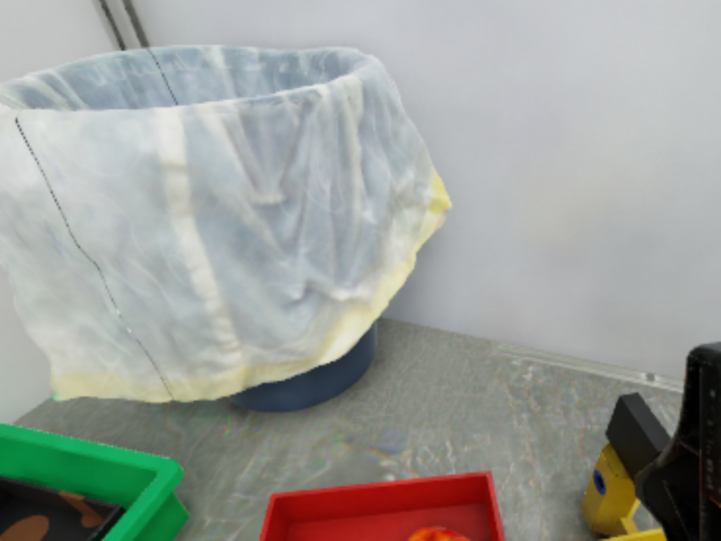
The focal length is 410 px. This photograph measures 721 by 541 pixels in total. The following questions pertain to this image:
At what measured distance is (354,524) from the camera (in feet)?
0.756

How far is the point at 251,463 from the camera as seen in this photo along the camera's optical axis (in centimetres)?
36.4

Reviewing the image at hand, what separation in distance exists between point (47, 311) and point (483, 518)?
317 millimetres

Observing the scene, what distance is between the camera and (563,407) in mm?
343

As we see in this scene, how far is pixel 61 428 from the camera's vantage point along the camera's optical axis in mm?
451

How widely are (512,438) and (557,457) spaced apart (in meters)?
0.043

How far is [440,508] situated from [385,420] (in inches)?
5.94

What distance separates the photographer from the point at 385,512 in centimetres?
23.1

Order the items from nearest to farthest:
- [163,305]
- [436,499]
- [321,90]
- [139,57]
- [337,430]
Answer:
[436,499] < [321,90] < [163,305] < [337,430] < [139,57]

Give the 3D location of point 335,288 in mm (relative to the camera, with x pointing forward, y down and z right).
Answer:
(319, 18, -12)

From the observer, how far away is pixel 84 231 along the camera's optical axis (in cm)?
28.0

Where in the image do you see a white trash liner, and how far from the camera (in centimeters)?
[172, 208], 26.8 centimeters

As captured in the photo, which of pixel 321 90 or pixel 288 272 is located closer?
pixel 321 90

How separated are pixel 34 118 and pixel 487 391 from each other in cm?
36.4

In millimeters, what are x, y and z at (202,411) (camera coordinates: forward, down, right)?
(435, 149, -149)

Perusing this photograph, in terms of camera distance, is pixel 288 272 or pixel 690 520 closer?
pixel 690 520

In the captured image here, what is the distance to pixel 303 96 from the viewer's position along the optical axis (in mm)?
267

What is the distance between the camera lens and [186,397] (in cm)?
33.4
